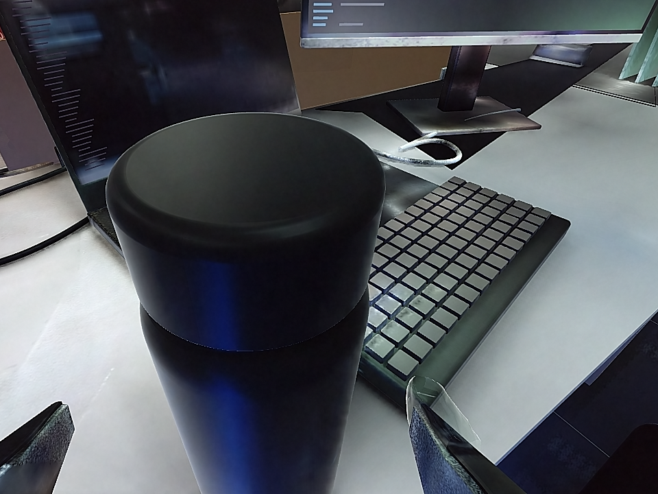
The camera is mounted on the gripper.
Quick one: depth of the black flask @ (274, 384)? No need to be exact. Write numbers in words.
Nine centimetres
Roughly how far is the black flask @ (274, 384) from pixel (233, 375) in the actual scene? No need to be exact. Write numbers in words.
One centimetre
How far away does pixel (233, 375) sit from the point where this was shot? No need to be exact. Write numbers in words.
Nine centimetres
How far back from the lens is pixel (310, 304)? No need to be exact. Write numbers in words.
Eight centimetres
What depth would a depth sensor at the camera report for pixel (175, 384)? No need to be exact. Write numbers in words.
Ten centimetres
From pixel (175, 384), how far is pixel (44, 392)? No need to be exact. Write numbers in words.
Twenty-four centimetres
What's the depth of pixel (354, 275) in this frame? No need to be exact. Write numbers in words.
Nine centimetres
